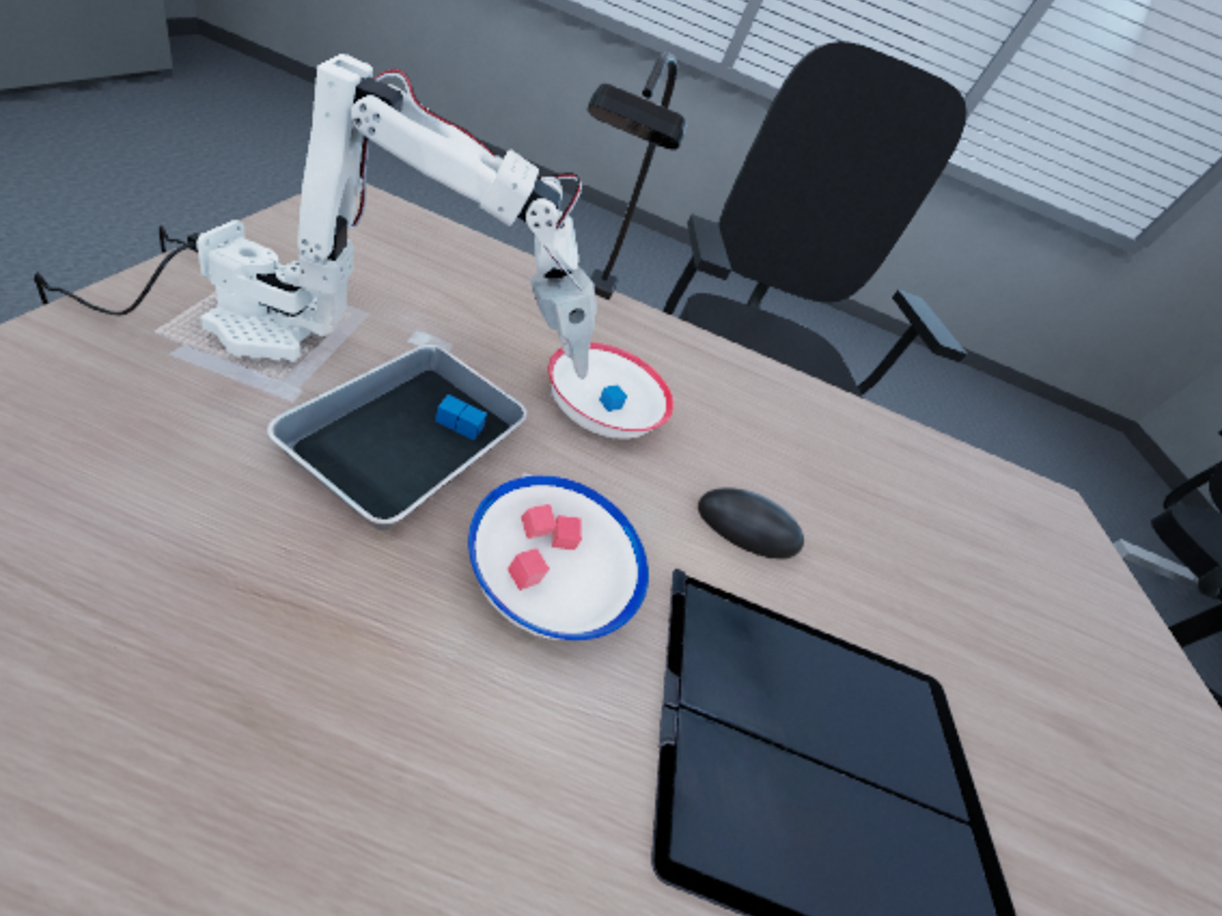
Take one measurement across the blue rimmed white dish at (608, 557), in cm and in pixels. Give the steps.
True size ~ 14.1 cm
Edge pixels: (469, 558), (646, 558)
Size in pixels = 646 - 469 = 177 px
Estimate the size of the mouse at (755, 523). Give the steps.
True size ~ 10.6 cm
Edge pixels: (700, 496), (802, 547)
Size in pixels = sqrt((802 - 700)**2 + (547 - 496)**2) = 114 px
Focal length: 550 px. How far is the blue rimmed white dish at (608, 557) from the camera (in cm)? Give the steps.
Depth = focal length * true size / size in pixels = 550 * 14.1 / 177 = 43.8 cm
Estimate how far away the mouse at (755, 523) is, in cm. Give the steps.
Depth = focal length * true size / size in pixels = 550 * 10.6 / 114 = 51.1 cm
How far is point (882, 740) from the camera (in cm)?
41.8
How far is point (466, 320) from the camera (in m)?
0.657
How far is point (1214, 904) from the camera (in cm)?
41.0
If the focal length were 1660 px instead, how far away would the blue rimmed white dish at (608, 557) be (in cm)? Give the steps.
Depth = focal length * true size / size in pixels = 1660 * 14.1 / 177 = 132.2 cm
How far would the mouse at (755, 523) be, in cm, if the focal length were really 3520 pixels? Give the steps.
Depth = focal length * true size / size in pixels = 3520 * 10.6 / 114 = 327.3 cm
